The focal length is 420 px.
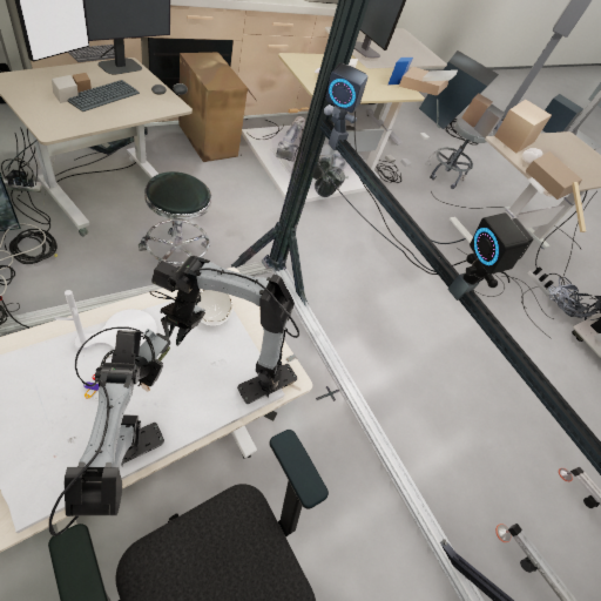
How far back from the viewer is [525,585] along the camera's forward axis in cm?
181.2

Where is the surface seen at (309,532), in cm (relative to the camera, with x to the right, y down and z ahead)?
(3.7, 96.7, 173.4)

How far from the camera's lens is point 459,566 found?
1711 mm

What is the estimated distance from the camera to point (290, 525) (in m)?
1.324

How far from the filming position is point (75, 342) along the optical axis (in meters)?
1.308

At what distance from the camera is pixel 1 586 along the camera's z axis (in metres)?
1.408

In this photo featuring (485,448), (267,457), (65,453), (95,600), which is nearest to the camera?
(95,600)

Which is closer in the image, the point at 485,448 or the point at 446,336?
the point at 485,448

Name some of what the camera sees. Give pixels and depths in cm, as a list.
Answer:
- office chair (211,538): 125.9 cm

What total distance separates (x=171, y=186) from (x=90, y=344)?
3.481 feet

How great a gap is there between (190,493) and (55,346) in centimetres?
83.4

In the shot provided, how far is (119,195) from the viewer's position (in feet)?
8.690

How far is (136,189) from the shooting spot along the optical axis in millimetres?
2719

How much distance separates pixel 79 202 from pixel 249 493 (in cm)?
206.8

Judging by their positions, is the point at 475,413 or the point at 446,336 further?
the point at 446,336

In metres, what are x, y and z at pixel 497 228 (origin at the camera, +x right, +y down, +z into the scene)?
(0.549, -0.202, 1.161)

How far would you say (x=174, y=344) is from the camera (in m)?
1.402

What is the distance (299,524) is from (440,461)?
783 mm
